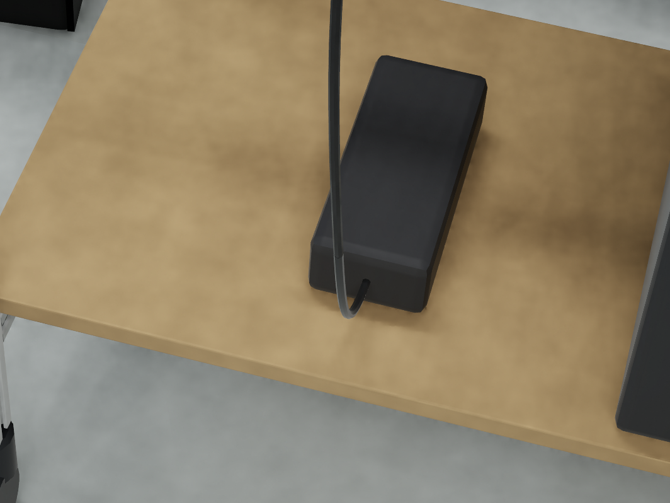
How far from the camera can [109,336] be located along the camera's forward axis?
100.3cm

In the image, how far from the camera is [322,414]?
118.1 cm

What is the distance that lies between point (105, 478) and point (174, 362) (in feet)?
0.292

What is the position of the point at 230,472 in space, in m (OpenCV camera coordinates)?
(-0.058, 0.123, 1.152)

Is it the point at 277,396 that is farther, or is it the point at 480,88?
the point at 277,396

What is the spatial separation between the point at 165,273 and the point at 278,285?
0.056m

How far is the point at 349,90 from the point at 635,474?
0.273 m

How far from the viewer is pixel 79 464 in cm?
115.0

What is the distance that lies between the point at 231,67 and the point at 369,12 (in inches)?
3.51

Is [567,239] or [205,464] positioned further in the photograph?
[205,464]

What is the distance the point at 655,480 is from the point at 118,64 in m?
0.379

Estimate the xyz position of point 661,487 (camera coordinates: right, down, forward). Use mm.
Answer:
(183, 132, 1162)

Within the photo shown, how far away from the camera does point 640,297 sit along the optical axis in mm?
1026

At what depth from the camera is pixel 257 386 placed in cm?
119.2

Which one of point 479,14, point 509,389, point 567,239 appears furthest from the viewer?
point 479,14

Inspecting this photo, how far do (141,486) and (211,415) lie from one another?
0.204ft

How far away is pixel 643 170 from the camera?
42.63 inches

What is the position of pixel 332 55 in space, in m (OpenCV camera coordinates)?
(-0.001, -0.070, 0.735)

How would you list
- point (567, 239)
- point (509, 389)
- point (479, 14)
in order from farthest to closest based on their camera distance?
1. point (479, 14)
2. point (567, 239)
3. point (509, 389)

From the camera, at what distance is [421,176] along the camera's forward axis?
1.021m

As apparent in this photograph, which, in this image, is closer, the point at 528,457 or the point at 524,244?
the point at 524,244

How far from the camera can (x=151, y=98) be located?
1.097 metres

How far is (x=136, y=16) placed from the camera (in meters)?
1.137
